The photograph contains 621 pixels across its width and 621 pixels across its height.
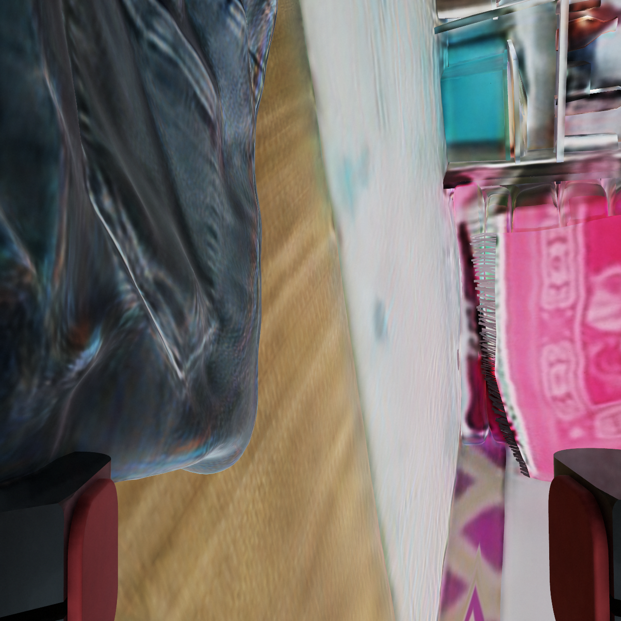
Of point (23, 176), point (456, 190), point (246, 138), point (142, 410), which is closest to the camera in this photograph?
point (23, 176)

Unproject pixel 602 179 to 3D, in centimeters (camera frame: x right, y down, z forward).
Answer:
(83.4, -37.4, 172.7)

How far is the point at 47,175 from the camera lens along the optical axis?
119 millimetres

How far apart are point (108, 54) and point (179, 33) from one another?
0.207 feet

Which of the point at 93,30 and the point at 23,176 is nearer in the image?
the point at 23,176

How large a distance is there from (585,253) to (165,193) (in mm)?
1473

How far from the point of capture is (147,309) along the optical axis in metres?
0.17

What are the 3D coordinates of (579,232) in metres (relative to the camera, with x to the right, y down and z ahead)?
(0.654, -0.190, 1.472)

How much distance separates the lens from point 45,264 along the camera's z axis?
4.49 inches

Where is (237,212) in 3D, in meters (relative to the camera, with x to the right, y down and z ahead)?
(-0.038, -0.051, 0.314)

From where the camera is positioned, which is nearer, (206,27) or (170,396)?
(170,396)

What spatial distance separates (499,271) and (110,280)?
1.52 m

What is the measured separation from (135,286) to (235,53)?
17.8 centimetres

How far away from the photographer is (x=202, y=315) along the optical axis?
23.8cm

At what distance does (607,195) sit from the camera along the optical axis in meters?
1.61

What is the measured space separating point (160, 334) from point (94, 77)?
0.08 meters

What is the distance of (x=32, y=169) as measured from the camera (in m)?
0.12

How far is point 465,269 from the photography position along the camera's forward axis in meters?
1.69

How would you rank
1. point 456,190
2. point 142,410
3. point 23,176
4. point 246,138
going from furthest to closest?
point 456,190, point 246,138, point 142,410, point 23,176

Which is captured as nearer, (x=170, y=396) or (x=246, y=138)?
(x=170, y=396)

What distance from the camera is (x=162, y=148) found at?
24.3cm

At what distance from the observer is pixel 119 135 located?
0.650ft

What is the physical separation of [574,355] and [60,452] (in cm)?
168.2
